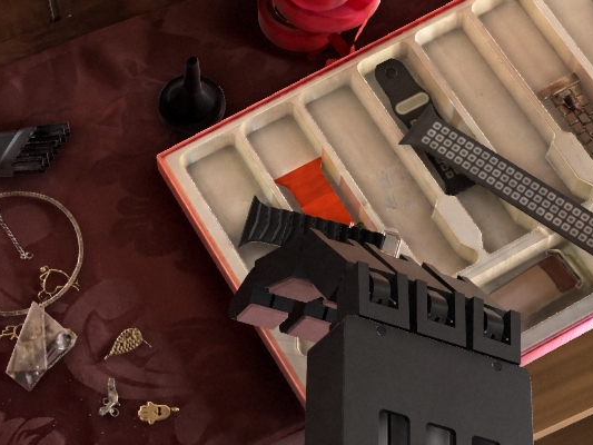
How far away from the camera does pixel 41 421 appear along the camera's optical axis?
1.087m

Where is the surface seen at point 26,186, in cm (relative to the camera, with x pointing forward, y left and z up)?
(115.5, 17.3, 2.3)

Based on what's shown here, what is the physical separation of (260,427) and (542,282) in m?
0.195

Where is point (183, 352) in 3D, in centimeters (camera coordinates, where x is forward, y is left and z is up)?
(110.6, 6.9, -7.9)

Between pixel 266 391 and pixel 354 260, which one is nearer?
pixel 354 260

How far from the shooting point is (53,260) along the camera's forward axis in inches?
44.60

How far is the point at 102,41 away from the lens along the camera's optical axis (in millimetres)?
1201

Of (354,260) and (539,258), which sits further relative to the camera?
(539,258)

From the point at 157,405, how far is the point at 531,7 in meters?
0.363

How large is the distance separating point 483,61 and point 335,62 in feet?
0.327

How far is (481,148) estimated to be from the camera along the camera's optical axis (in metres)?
1.141

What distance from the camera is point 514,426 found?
0.880 m

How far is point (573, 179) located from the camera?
1.141 m

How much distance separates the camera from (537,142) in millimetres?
1165

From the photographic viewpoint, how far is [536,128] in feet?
3.831

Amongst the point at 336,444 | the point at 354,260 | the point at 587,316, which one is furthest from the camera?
the point at 587,316

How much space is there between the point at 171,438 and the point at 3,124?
0.243m
